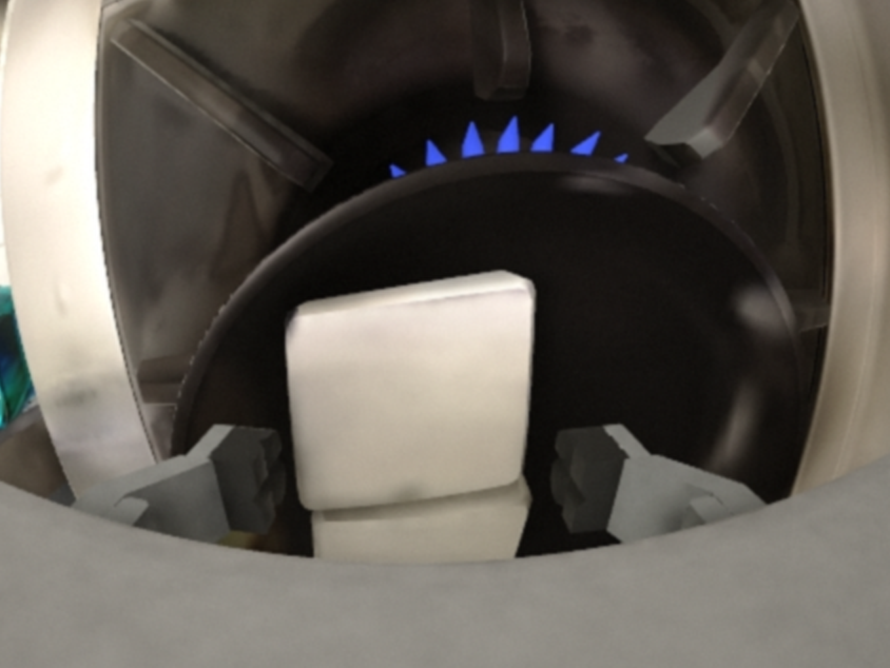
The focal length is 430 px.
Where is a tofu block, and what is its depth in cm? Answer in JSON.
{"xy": [375, 394], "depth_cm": 8.8}
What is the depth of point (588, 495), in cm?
7.3
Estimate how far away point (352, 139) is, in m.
0.15
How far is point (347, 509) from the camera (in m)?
0.10
